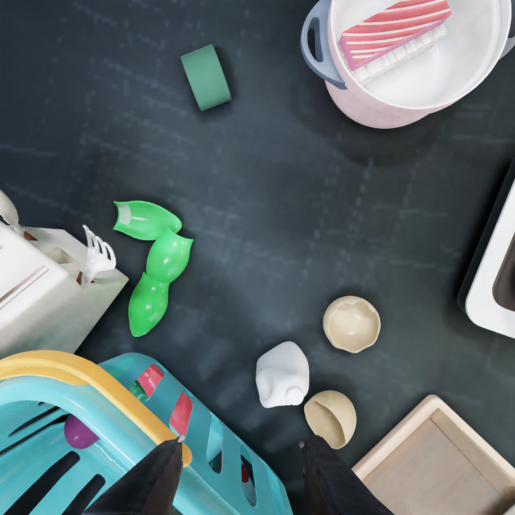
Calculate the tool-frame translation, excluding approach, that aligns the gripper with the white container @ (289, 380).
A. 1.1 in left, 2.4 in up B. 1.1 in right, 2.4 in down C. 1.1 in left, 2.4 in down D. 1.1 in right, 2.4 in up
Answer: B
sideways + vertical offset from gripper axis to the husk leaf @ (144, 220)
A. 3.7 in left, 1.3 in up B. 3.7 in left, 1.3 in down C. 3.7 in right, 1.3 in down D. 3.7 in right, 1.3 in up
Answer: A
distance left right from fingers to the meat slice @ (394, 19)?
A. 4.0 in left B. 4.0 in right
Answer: B
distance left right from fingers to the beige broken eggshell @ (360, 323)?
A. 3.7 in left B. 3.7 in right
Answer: B
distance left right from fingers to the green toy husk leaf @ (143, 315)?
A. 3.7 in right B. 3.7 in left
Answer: B
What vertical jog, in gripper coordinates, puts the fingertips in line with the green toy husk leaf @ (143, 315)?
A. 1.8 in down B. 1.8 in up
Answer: A
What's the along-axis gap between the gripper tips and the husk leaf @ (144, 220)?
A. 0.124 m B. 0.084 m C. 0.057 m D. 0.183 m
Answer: D
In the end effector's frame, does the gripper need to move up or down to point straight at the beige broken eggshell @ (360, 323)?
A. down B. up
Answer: A
